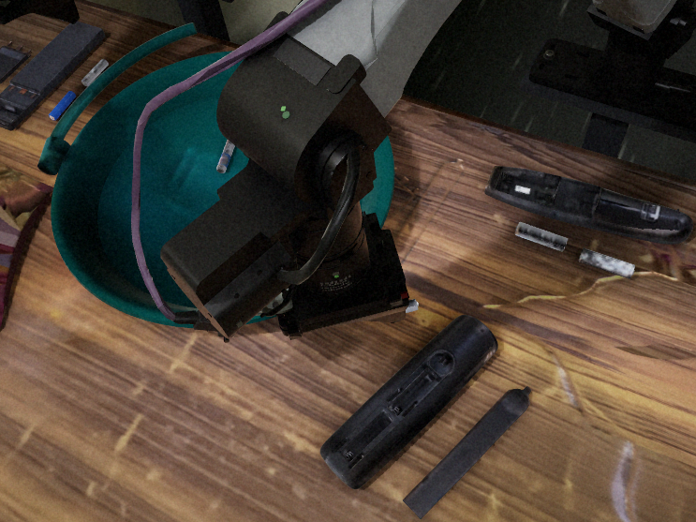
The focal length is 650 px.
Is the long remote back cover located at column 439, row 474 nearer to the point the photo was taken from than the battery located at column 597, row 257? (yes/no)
yes
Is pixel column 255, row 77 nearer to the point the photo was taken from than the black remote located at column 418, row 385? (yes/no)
yes
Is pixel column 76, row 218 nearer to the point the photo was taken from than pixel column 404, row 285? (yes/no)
no
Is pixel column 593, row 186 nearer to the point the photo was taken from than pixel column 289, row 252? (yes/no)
no
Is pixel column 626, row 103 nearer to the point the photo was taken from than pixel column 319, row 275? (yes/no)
no
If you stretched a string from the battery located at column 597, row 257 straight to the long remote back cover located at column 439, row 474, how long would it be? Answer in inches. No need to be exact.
10 inches
